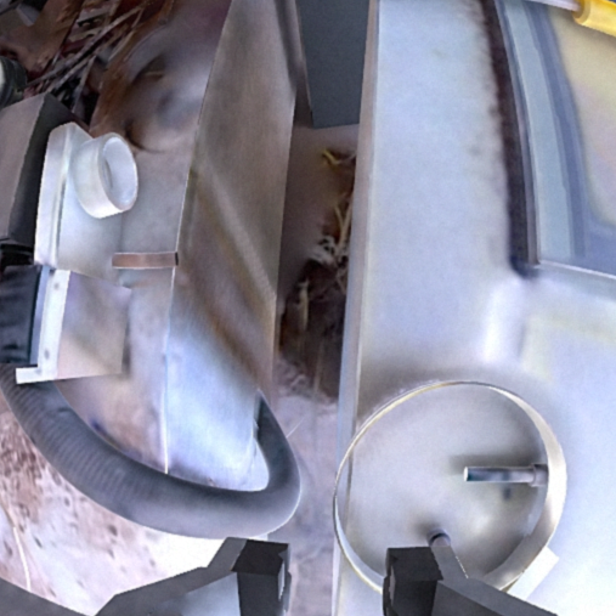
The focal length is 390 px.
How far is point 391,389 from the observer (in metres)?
0.122

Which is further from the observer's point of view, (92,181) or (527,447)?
(92,181)

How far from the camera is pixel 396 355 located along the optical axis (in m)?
0.123

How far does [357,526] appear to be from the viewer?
11.7cm

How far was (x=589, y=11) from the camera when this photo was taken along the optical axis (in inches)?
4.37

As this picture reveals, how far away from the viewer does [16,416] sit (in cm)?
26.2

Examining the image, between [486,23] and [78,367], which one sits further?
[78,367]

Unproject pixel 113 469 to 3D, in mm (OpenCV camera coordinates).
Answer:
(-156, 122, 261)

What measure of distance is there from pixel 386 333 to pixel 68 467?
0.278 m

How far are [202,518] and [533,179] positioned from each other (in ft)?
1.059

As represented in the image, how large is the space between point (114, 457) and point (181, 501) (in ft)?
0.215

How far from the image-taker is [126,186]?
0.326m

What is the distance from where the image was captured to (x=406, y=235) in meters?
0.127

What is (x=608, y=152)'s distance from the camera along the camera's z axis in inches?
4.63

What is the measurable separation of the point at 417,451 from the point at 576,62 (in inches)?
7.29

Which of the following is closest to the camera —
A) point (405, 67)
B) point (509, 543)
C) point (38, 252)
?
point (509, 543)

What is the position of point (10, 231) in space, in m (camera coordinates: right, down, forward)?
(-0.261, -0.076, 0.269)
